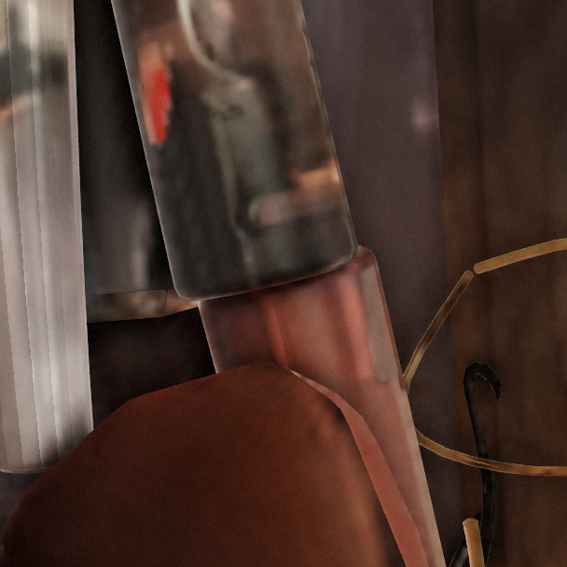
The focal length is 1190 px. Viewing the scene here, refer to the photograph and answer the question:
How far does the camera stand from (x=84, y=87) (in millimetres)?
126

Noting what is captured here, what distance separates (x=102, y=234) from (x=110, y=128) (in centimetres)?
1.1

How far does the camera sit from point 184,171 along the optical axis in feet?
0.38

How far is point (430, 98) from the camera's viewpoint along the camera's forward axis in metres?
0.16

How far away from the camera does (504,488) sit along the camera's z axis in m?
0.15

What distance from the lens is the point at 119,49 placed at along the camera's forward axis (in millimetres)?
127

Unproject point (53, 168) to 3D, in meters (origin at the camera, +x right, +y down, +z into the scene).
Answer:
(-0.022, -0.011, 0.113)

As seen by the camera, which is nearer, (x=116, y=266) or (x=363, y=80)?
(x=116, y=266)

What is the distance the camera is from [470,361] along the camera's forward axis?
15.6 centimetres

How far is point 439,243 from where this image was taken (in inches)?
6.15

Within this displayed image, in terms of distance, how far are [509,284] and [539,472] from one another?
2.5 centimetres

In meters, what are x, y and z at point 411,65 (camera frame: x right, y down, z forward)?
(0.016, -0.028, 0.155)

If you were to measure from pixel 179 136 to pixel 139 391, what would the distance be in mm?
38

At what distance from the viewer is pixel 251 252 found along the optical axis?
11.4 cm

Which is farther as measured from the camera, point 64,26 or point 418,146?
point 418,146

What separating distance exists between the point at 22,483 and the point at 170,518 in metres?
0.04
